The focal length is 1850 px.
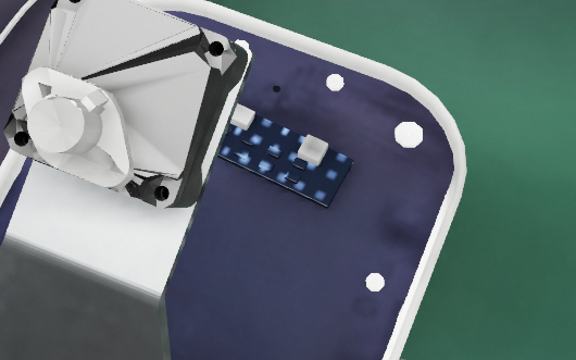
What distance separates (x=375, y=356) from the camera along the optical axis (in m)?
0.37

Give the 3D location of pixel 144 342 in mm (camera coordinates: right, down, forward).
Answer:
(-21, 24, 273)

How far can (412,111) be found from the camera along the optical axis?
399 millimetres

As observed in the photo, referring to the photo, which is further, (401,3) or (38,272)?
(401,3)

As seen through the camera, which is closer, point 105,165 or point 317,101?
point 105,165

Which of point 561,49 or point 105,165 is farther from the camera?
point 561,49

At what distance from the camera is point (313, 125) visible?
1.296ft

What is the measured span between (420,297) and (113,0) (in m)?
0.14

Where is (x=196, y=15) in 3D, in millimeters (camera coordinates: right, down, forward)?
(-20, -36, 406)

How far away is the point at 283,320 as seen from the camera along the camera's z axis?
1.220 feet

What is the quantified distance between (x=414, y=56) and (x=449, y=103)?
0.73 inches

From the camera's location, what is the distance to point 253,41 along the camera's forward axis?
1.326 ft

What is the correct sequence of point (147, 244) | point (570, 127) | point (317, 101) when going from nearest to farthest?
point (147, 244), point (317, 101), point (570, 127)

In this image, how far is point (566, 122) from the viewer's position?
530mm

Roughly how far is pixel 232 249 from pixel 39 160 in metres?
0.13

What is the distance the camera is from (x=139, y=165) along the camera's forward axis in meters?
0.25

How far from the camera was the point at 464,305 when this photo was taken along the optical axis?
0.50 meters

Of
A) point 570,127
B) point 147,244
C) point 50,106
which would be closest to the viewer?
point 50,106

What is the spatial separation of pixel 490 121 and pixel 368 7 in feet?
0.17

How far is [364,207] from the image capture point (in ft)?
1.27

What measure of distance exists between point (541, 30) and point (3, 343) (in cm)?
29.8

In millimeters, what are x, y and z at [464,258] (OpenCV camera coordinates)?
(48, 21, 505)

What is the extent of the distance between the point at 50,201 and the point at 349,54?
0.14m
